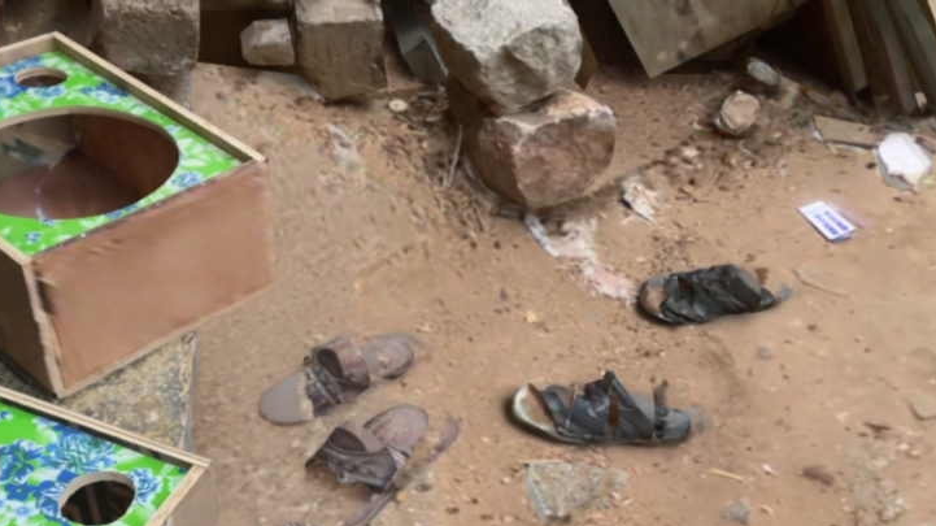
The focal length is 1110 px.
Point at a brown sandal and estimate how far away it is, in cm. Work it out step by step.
Location: (343, 364)
Edge pixels: (319, 349), (347, 402)
Size in the image = sqrt((347 - 319)^2 + (402 - 349)^2) = 60 px
Actual size: about 9.1 cm
Depth = focal length * actual size / size in the image = 1110 * 9.1 / 60 = 168.3 cm
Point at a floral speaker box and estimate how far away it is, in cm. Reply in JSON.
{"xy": [91, 198], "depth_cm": 152.5}
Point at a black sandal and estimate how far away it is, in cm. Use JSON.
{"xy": [667, 420], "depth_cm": 178.0}
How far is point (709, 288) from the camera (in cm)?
199.2
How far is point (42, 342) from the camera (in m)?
1.184
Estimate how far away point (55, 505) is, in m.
0.915
